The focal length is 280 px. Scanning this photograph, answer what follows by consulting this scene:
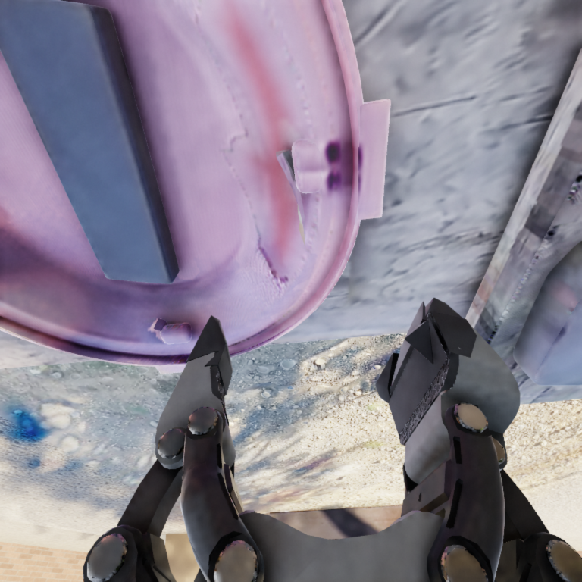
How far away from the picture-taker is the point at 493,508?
58 millimetres

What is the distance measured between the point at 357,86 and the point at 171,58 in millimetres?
96

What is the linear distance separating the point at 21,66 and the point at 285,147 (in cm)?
12.4

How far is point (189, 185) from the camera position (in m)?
0.177

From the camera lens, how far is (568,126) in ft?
0.462

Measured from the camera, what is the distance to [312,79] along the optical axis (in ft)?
0.383

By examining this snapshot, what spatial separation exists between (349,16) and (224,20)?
0.058m

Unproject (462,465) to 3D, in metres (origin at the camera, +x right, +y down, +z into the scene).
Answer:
(0.041, 0.041, 0.065)

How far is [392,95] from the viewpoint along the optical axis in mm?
149

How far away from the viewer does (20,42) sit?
12.0 cm

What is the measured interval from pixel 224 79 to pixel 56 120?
0.087 metres

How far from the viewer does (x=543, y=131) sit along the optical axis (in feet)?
0.522

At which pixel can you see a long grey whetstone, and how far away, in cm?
(83, 107), 13.6 cm

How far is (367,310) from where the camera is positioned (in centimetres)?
25.3

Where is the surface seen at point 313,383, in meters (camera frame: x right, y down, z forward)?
(0.138, 0.567, 1.701)

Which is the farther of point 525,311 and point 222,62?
point 525,311

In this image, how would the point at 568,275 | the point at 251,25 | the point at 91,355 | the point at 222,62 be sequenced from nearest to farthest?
the point at 251,25 → the point at 222,62 → the point at 568,275 → the point at 91,355

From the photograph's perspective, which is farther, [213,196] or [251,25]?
[213,196]
